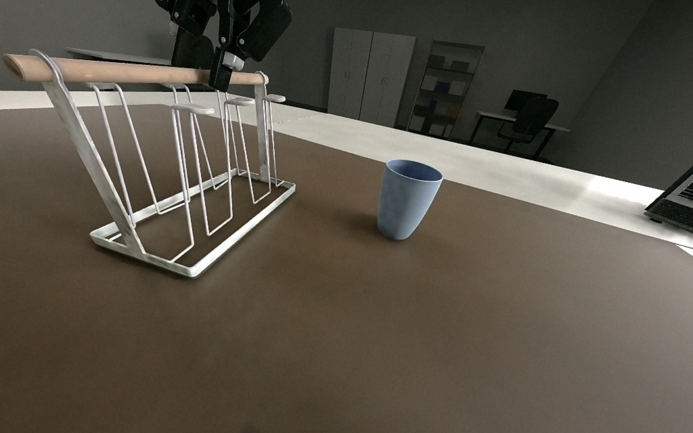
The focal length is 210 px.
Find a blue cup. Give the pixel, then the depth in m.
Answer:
(410, 182), 0.258 m

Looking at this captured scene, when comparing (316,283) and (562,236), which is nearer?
(316,283)

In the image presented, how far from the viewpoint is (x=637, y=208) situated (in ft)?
2.04

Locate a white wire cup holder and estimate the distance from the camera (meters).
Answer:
(94, 75), 0.149 meters

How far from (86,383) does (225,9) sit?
1.020 ft

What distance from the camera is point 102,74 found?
0.15m

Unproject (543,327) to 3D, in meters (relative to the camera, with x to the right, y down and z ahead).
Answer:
(0.216, 0.122, 0.232)

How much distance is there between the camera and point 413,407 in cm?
15.7

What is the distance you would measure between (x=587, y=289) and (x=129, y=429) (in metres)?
0.50

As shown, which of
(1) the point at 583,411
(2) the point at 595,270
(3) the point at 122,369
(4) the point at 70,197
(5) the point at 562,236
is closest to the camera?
(3) the point at 122,369

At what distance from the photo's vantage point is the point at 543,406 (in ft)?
0.56

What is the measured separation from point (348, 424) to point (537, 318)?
0.24 metres

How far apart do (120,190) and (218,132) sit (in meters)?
0.37

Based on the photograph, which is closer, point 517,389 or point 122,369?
point 122,369

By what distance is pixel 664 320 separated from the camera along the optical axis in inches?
10.49

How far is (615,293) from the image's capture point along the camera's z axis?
0.29 metres

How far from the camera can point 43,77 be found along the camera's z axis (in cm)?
13.0

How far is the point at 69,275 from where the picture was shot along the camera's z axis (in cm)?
20.2

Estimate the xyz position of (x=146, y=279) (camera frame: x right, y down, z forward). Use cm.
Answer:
(-19.9, 6.2, 21.0)
